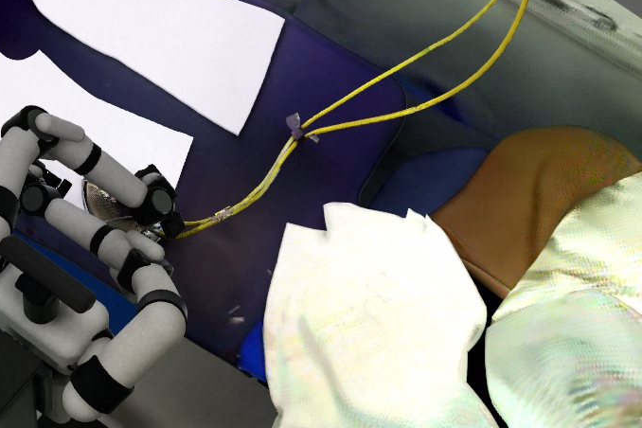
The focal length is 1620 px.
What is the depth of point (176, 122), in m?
3.440
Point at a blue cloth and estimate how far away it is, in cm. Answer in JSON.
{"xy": [249, 360], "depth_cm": 323.4}
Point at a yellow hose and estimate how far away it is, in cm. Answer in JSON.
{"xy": [498, 52], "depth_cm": 281.6}
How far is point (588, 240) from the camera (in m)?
3.267
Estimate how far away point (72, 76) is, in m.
3.455
